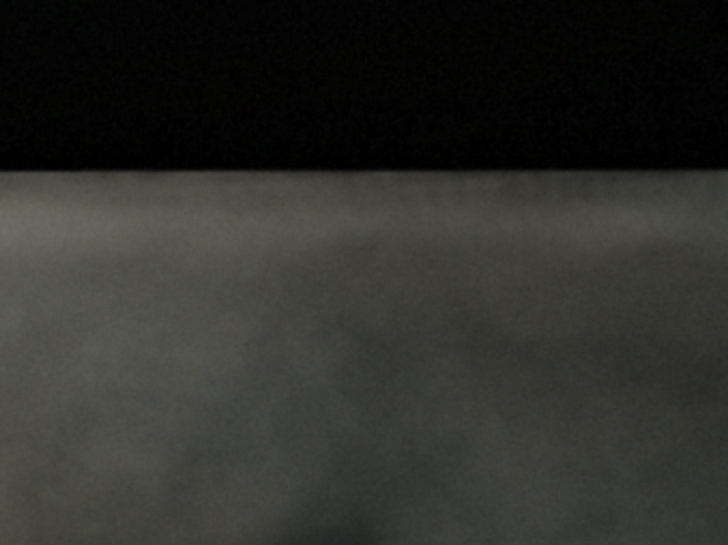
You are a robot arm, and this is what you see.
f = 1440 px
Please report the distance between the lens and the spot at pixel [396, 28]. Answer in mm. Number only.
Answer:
122
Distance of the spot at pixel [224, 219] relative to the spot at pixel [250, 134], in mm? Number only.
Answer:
11
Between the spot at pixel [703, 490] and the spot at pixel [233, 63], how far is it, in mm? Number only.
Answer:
50
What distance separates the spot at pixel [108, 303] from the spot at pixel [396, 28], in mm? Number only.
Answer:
35
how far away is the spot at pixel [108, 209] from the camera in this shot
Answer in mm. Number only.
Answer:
109
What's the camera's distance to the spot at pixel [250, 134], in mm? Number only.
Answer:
119
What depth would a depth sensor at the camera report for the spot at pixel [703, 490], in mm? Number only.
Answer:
114
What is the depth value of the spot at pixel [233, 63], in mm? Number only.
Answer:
119
